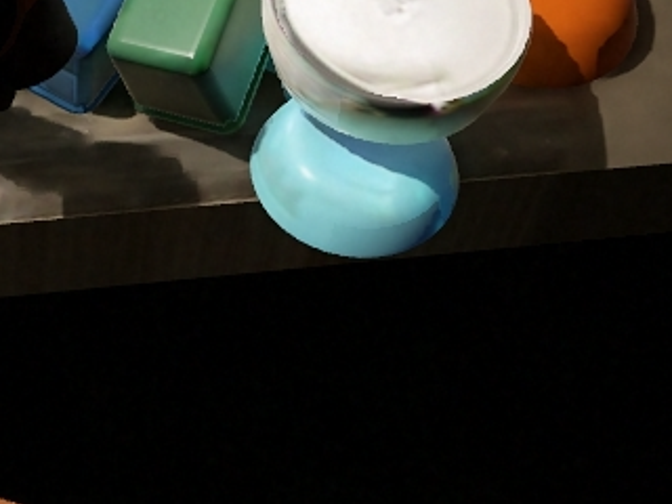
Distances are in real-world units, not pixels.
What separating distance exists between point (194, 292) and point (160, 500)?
23.5 cm

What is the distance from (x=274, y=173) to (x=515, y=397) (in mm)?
1090

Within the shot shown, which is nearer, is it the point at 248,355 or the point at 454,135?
the point at 454,135

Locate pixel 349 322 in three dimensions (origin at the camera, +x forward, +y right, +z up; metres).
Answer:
(2.127, 0.014, -0.073)

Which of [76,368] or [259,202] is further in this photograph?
[76,368]

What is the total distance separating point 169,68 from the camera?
1037 millimetres

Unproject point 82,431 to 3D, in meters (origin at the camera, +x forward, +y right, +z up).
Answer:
(2.021, -0.251, -0.178)

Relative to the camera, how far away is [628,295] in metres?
2.194

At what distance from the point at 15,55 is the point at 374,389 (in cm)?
117.9

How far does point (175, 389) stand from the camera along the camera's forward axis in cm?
205.9

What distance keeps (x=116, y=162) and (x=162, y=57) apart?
2.74 inches

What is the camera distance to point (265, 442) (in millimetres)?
2045

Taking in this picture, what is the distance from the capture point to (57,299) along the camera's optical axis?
2.090 metres

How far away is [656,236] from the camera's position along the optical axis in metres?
2.236

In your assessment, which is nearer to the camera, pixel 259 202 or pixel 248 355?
pixel 259 202

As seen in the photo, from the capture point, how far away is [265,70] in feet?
3.715

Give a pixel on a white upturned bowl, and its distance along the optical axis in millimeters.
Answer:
(393, 3), 1056 millimeters

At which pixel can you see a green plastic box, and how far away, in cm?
(183, 15), 104.1 cm

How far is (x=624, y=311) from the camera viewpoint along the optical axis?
2.182 m
